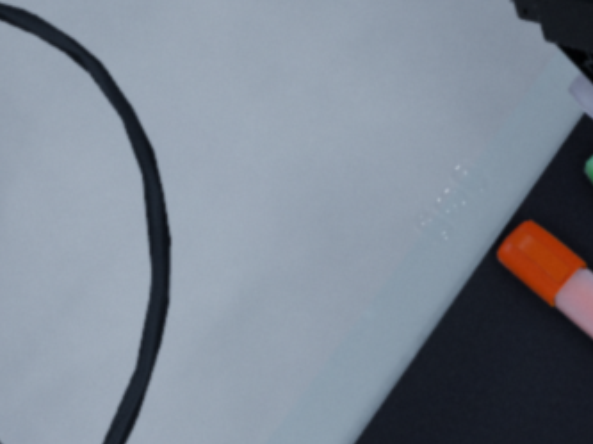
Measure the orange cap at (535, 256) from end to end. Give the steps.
True span ≈ 3.6 cm
Endpoints: (509, 234), (566, 282)
Span in pixels = √((566 − 509)² + (282 − 234)²) = 75 px
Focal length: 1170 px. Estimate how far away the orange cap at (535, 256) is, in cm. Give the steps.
Distance = focal length × true span / span in pixels = 1170 × 3.6 / 75 = 56.2 cm
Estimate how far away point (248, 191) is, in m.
0.632
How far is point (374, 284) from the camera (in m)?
0.595
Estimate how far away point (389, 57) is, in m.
0.656
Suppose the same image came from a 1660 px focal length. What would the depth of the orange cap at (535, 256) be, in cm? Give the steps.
Distance = focal length × true span / span in pixels = 1660 × 3.6 / 75 = 79.7 cm
